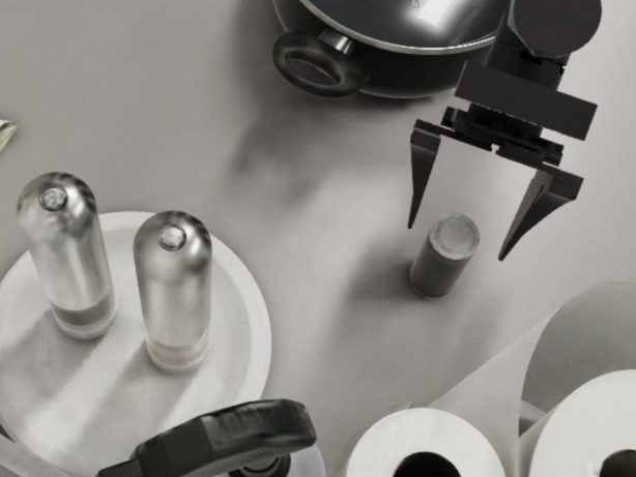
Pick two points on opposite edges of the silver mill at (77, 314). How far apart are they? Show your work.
True size ~ 5.0 cm
Opposite edges: (56, 321), (116, 302)
Size in the image = sqrt((116 - 56)**2 + (321 - 302)**2) = 63 px
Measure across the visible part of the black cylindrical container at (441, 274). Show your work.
True size ~ 4.0 cm
Opposite edges: (414, 260), (456, 282)
Size in the image = sqrt((456 - 414)**2 + (282 - 260)**2) = 47 px
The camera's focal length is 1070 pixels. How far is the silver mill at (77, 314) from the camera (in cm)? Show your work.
Depth = focal length * true size / size in the image = 1070 * 5.0 / 63 = 84.9 cm
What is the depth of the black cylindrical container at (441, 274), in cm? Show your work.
Depth = focal length * true size / size in the image = 1070 * 4.0 / 47 = 91.1 cm
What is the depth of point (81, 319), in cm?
82.7
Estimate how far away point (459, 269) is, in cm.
86.4
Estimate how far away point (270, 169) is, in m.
0.959
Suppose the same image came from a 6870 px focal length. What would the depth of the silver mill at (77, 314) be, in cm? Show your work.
Depth = focal length * true size / size in the image = 6870 * 5.0 / 63 = 545.2 cm
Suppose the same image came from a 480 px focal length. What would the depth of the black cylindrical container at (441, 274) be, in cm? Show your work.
Depth = focal length * true size / size in the image = 480 * 4.0 / 47 = 40.9 cm
